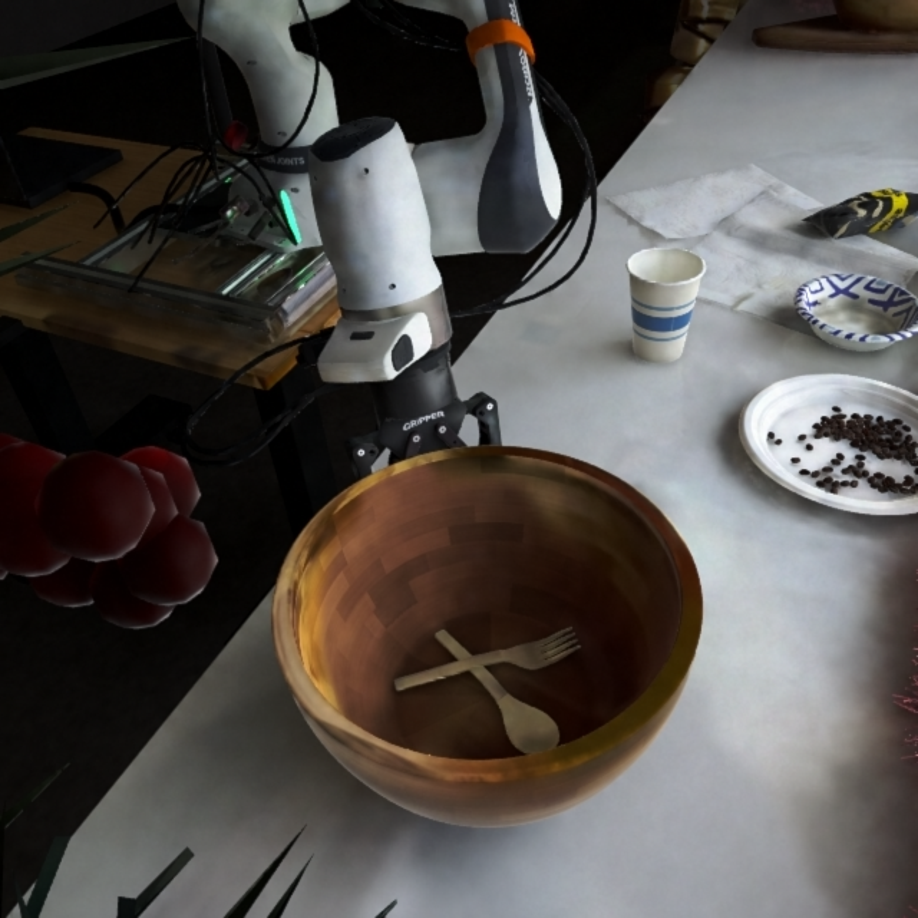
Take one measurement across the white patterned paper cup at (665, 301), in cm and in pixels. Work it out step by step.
Real span ~ 13.7 cm
Edge pixels: (665, 246), (665, 362)
Apparent span = 362 - 246 = 116 px
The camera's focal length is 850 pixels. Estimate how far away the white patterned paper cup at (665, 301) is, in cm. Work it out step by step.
Distance = focal length * real span / apparent span = 850 * 13.7 / 116 = 100.4 cm
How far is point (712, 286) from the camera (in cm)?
115.7
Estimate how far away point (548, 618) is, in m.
0.73
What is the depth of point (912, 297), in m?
1.04
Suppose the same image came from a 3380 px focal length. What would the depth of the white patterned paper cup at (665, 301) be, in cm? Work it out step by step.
Distance = focal length * real span / apparent span = 3380 * 13.7 / 116 = 399.2 cm
